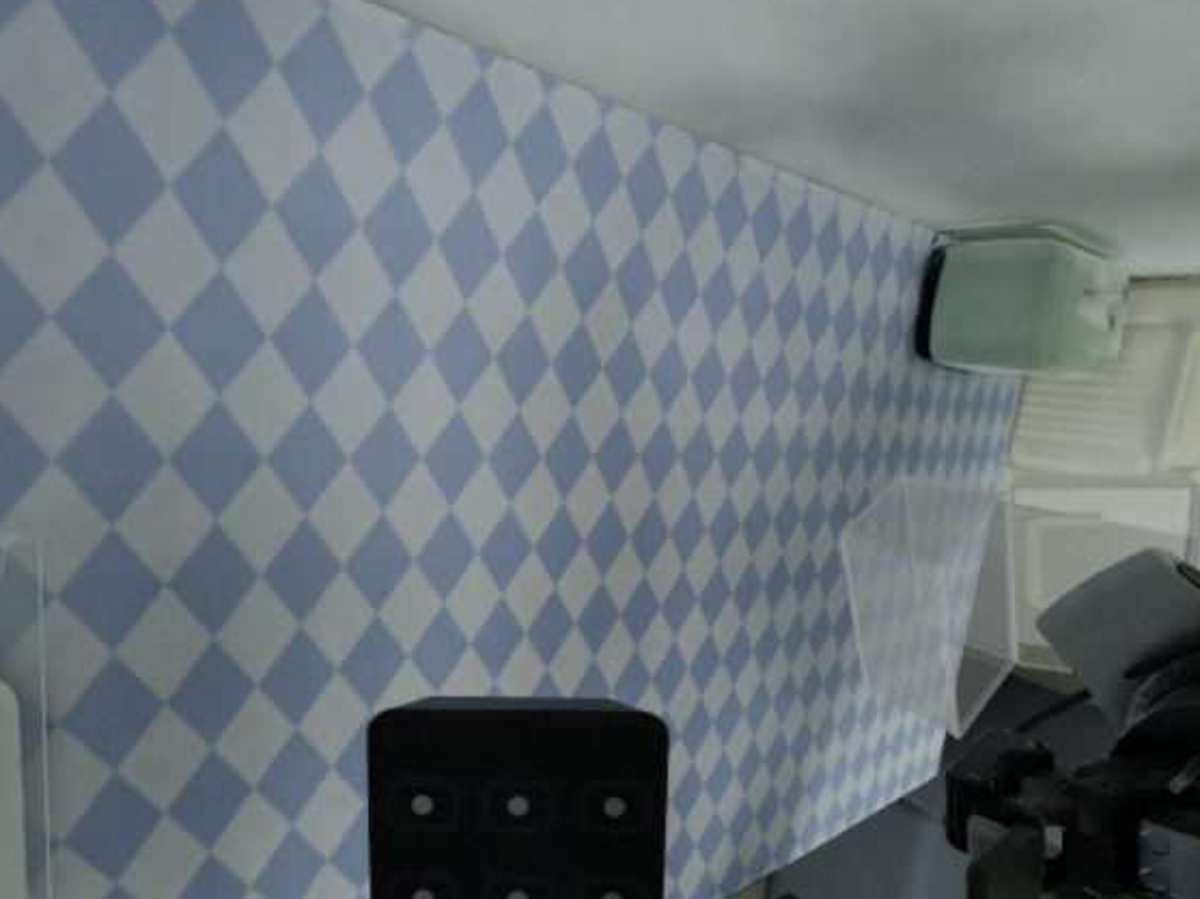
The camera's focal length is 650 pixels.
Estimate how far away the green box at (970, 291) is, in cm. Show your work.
Physical span ≈ 11.7 cm
Edges: (967, 241), (976, 372)
Span in the image = √((976 − 967)² + (372 − 241)²) = 131 px
Distance = focal length × physical span ÷ span in the image = 650 × 11.7 ÷ 131 = 58.1 cm
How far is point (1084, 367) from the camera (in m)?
0.55
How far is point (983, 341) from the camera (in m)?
0.54
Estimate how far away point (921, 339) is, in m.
0.58
